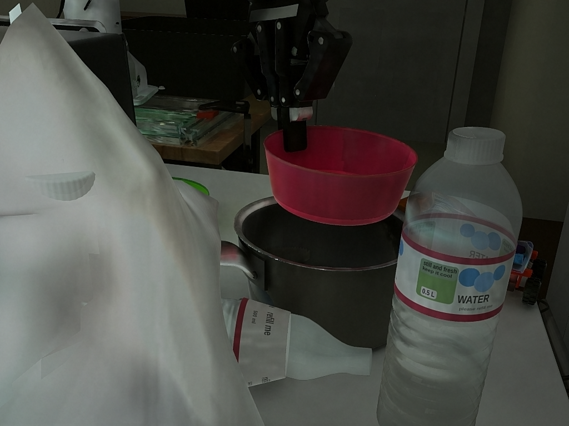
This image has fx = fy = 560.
Operator: what is distance of the bottle near (464, 192) to the camera
(in millimetres)
Robot: 283
Operator: Which is nearest the camera out of the red bowl near (336, 161) and point (150, 21)?
Robot: red bowl near (336, 161)
Operator: Has point (213, 37) got more than 2700 mm of space between it and the camera? True or false?
Robot: false
Operator: How far does point (49, 112) lie from the point of view of this shot (millimetres)?
Robot: 224
